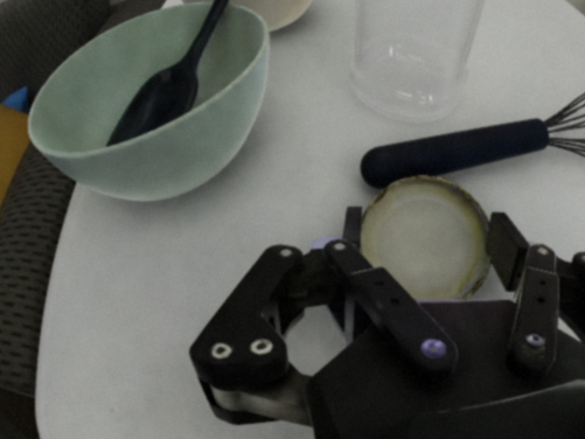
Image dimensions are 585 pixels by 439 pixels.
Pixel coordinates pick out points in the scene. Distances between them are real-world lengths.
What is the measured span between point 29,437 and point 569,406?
1.256 m

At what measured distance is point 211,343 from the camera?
0.082 meters

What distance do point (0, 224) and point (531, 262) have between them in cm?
44.9

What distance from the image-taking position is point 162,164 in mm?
147

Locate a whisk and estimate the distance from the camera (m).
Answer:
(520, 139), 0.169 m

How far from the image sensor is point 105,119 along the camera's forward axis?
22.4 cm

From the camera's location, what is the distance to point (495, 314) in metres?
0.084

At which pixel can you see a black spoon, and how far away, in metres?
(148,112), 0.214 metres

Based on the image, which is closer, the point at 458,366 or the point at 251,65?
the point at 458,366

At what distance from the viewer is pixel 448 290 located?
15.2cm

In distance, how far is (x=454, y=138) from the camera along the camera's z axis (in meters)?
0.174

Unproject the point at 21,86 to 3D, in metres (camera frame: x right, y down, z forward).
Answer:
(-0.551, -0.243, 0.519)

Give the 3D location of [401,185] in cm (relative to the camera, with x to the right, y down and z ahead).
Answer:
(5.4, -1.7, 16.8)

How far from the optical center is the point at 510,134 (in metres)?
0.170

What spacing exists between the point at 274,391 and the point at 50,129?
0.648 feet

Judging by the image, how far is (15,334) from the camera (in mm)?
236

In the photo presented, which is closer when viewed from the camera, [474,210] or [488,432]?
[488,432]

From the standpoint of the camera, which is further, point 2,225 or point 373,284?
point 2,225

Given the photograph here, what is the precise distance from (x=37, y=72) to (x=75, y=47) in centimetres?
10.0
